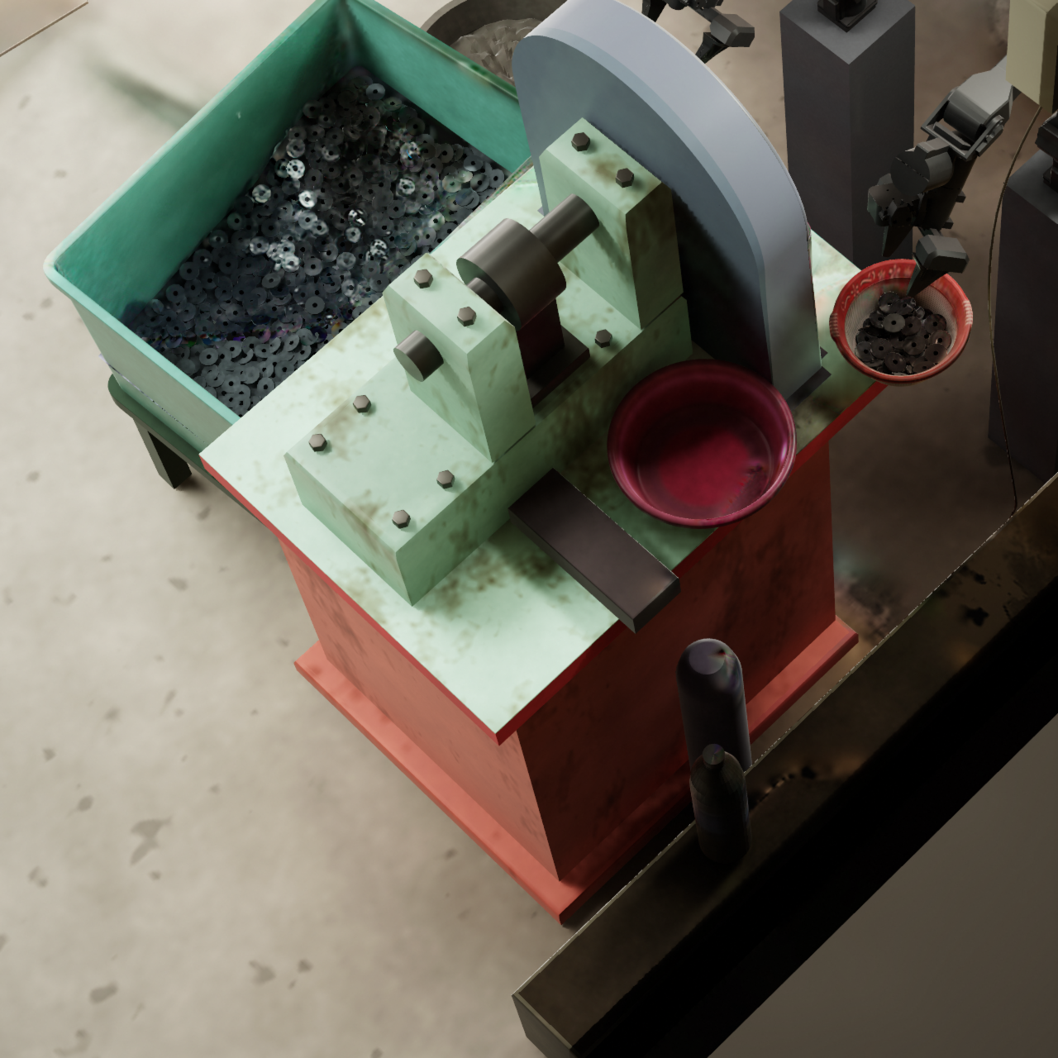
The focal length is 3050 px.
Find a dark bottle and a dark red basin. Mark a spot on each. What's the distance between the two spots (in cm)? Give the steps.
Dark bottle: pixel (722, 793), depth ≈ 424.1 cm
Dark red basin: pixel (717, 427), depth ≈ 417.2 cm
Difference in the image plane ≈ 50.6 cm
Depth difference = 424.1 − 417.2 = 6.9 cm
Distance = √(difference in the image plane² + depth difference²) = √(50.6² + 6.9²) = 51.1 cm
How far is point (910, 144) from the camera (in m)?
4.769
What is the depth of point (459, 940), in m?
4.700
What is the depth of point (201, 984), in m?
4.712
